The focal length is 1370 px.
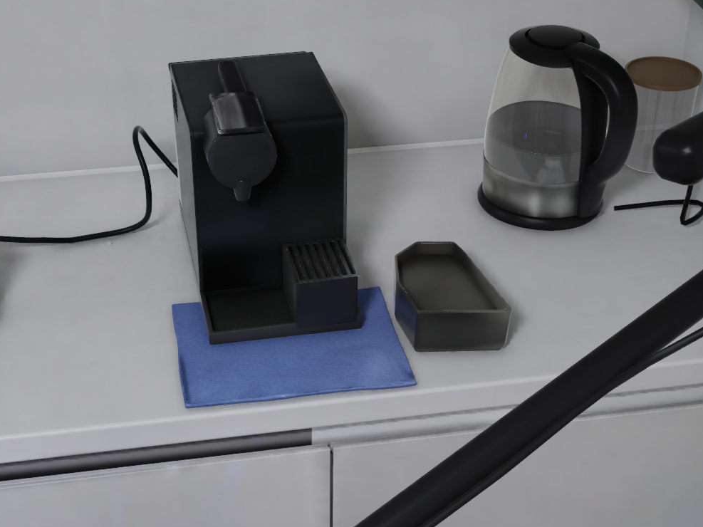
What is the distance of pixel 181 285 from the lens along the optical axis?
5.488 ft

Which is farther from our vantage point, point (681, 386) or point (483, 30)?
point (483, 30)

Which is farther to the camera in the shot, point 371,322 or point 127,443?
point 371,322

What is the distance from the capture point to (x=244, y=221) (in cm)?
157.9

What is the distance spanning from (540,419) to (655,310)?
0.101 meters

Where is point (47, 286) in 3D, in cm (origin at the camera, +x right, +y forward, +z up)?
(-36.9, 166.7, -2.8)

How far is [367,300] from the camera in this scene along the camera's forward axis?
5.372 feet

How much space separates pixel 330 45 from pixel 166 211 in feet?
1.061

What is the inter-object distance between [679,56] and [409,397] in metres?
0.797

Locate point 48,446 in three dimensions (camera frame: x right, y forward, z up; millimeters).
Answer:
(-317, 1436, -191)

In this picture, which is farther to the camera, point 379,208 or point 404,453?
point 379,208

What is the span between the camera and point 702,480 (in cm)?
165.3

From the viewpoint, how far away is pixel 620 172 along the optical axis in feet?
6.353

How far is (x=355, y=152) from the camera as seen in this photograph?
1.980 meters

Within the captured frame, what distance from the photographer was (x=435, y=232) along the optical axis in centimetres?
178.8

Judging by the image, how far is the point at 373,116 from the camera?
1.960m

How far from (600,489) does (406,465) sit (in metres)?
0.249

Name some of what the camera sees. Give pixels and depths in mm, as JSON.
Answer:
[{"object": "round brown lid", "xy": [639, 72], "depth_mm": 1899}, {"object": "blue cloth", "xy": [343, 355], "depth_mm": 1542}, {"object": "glass kettle", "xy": [524, 162], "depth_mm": 1754}, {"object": "black coffee machine", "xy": [286, 108], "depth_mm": 1549}, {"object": "dark grey tray", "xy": [440, 298], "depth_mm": 1576}]
